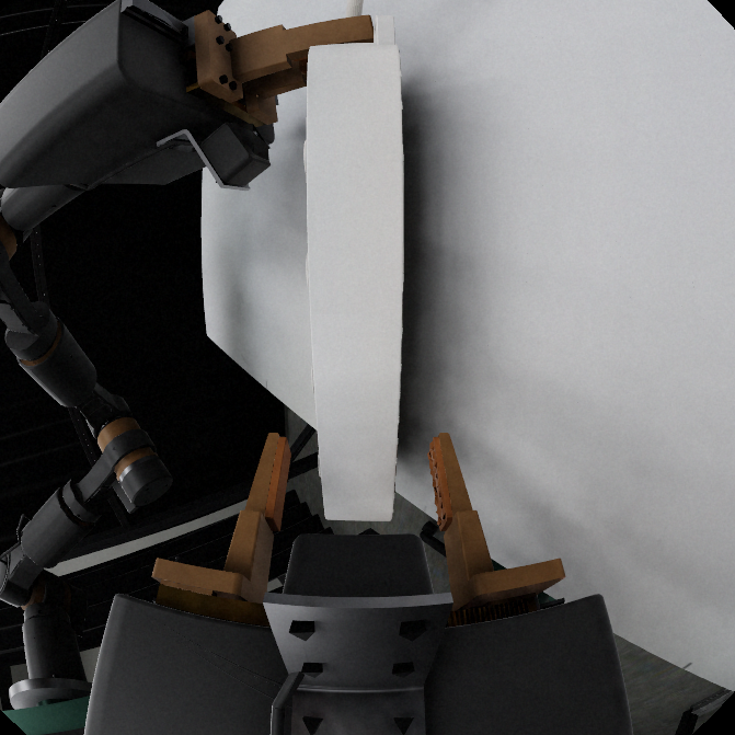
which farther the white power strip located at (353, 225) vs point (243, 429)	Point (243, 429).
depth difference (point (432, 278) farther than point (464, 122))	38 millimetres.
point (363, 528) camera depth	1683 millimetres.
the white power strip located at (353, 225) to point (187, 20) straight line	115 millimetres.
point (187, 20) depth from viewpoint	71 millimetres.
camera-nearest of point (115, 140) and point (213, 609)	Point (213, 609).
